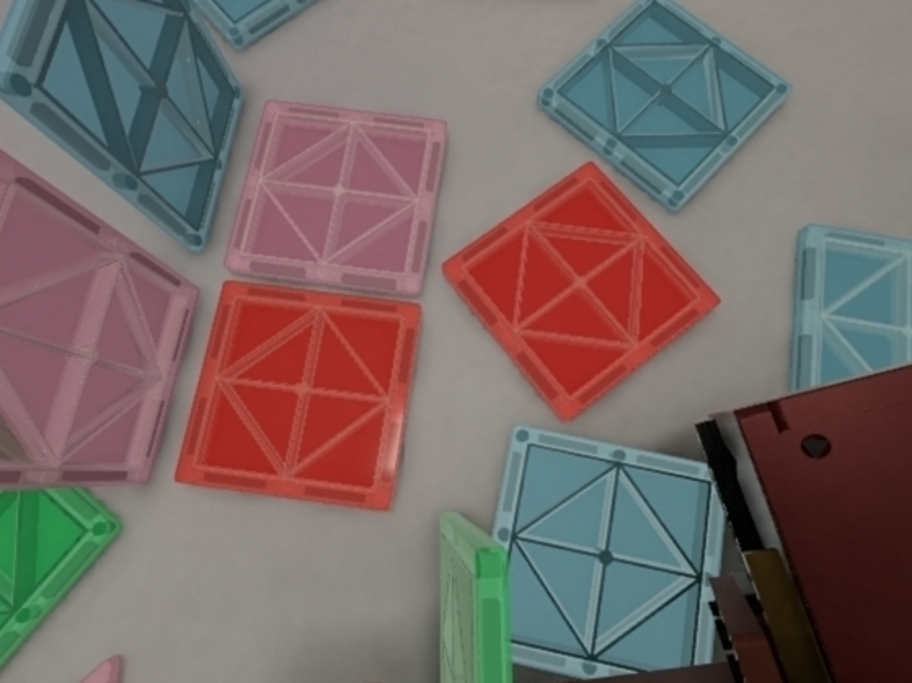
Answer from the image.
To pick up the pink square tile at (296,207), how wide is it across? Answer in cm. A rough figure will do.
Looks like 8 centimetres.

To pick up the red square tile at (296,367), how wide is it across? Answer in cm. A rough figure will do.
Looks like 7 centimetres.

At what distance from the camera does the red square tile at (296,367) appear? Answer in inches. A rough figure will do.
6 inches.

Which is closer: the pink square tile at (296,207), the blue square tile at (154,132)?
Going with the blue square tile.

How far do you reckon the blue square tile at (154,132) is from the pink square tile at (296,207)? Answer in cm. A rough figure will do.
Best guess: 5 centimetres.

